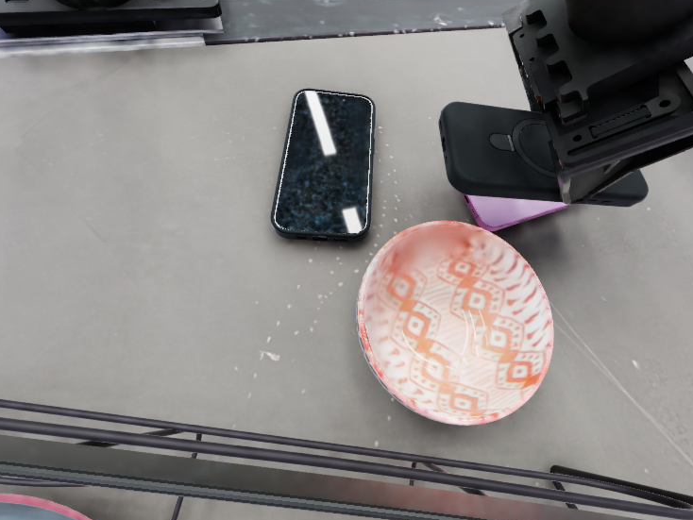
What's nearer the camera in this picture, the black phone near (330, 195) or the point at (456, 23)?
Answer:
The black phone near (330, 195)
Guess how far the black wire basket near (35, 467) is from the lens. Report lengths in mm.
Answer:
58 mm
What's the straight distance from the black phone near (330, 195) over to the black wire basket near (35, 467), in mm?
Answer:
208 mm
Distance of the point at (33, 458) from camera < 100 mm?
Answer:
Yes
